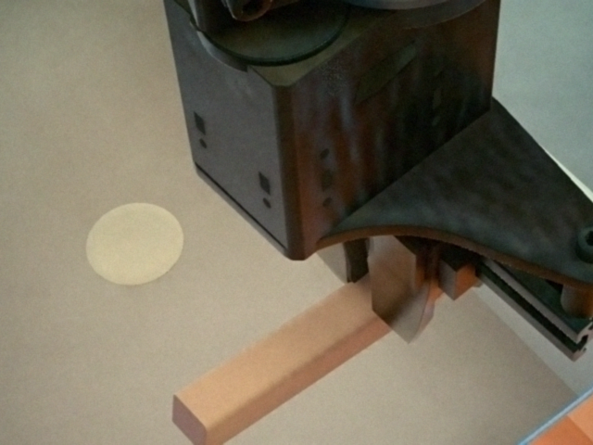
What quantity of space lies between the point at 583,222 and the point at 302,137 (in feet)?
0.173

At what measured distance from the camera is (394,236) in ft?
0.848

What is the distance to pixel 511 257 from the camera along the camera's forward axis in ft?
0.771

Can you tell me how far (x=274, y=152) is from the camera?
0.217 m

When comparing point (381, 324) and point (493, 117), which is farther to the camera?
point (381, 324)

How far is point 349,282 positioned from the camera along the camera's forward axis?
0.304m

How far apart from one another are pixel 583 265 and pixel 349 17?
0.057m

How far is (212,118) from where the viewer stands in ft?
0.752

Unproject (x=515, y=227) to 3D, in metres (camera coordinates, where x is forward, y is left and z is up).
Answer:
(0.238, -0.035, -0.001)

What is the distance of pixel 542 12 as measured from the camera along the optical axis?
3.762 ft

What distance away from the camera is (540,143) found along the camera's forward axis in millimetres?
1077

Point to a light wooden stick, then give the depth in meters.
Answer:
(201, 417), 0.278 meters

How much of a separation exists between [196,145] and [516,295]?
0.063 m

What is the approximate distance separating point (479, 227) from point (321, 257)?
72mm

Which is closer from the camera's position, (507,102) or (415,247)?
(415,247)

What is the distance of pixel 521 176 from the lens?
0.799 ft

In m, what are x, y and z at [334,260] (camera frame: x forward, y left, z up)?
(0.300, -0.008, -0.008)

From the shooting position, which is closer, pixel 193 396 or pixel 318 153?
pixel 318 153
